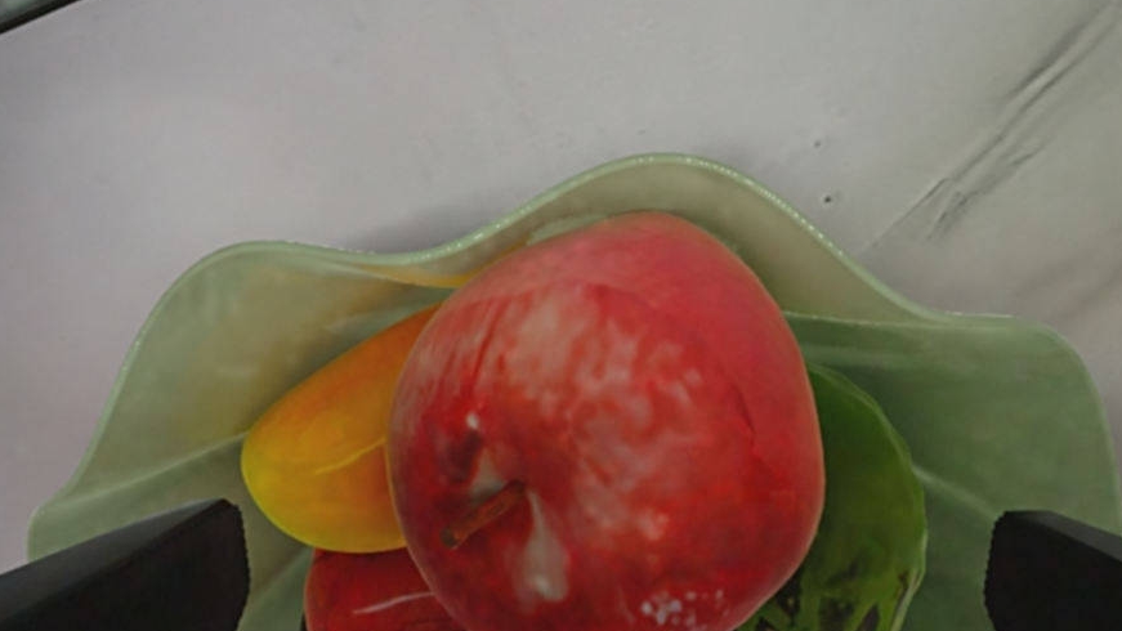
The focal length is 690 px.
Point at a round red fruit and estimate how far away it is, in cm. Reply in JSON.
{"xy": [637, 466], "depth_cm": 7.9}
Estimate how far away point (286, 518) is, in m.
0.138
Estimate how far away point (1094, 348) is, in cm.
19.0
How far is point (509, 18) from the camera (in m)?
0.153
